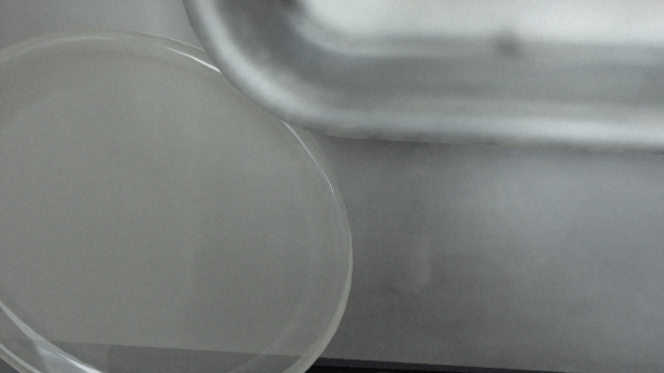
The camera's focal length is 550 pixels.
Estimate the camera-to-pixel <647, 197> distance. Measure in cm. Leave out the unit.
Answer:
13.9
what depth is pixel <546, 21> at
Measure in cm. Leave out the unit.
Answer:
12.1
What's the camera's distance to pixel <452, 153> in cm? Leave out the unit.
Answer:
13.7
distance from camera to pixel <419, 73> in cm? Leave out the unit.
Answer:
11.4
